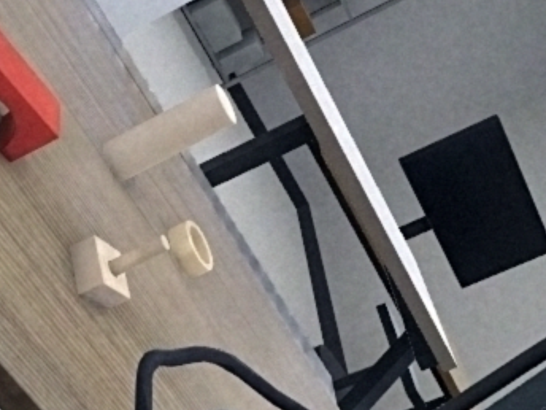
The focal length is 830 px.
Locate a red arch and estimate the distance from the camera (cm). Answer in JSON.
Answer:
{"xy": [16, 78], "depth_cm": 39.7}

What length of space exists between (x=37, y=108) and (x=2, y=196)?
46 mm

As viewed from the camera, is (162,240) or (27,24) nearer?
(162,240)

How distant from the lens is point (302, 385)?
0.817m

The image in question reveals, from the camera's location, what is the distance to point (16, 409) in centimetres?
35.5

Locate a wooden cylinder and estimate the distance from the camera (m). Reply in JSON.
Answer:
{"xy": [180, 126], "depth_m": 0.553}

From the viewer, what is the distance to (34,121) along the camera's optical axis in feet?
1.340

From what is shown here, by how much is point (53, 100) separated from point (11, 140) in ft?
0.106

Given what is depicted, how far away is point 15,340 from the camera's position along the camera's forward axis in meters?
0.359

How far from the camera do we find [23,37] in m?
0.514

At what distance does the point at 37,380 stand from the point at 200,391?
7.82 inches

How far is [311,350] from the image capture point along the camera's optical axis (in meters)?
0.941

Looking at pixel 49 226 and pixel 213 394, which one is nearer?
pixel 49 226

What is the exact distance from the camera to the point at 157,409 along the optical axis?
473 millimetres

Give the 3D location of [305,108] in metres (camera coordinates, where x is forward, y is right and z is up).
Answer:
(0.726, 0.028, 0.084)

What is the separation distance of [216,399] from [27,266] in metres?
0.216

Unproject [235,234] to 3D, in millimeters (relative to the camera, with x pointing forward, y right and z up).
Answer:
(839, -38, -29)

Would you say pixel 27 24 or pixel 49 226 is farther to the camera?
pixel 27 24

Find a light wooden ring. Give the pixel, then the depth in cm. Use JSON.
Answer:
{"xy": [196, 258], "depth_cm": 61.4}

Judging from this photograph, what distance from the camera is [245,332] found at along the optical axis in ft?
2.320
